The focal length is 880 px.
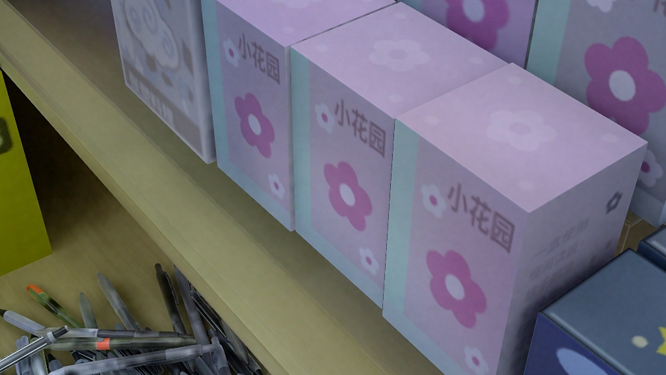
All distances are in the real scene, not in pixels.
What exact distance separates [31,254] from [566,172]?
685 millimetres

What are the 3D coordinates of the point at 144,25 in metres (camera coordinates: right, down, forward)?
(-0.112, -0.096, 0.523)

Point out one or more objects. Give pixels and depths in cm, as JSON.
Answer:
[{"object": "pen", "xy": [121, 362], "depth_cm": 75.6}]

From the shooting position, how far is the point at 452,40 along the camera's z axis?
0.414 metres

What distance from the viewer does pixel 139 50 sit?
1.793 ft

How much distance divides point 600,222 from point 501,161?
5.6 cm

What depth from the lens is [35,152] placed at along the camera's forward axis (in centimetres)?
103.1

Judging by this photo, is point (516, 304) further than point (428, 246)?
No

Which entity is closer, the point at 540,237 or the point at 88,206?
the point at 540,237

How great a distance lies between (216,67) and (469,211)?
19.0cm

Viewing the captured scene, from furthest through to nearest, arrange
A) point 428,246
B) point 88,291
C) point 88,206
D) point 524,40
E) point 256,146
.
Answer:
1. point 88,206
2. point 88,291
3. point 256,146
4. point 524,40
5. point 428,246

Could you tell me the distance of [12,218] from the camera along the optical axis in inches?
33.44

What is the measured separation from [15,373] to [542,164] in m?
0.607

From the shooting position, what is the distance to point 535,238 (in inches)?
12.98

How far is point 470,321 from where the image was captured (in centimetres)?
37.5

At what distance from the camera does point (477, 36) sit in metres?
0.436

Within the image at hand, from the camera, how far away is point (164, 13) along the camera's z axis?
1.610 feet

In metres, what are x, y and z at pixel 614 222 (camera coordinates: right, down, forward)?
(0.118, 0.015, 0.369)
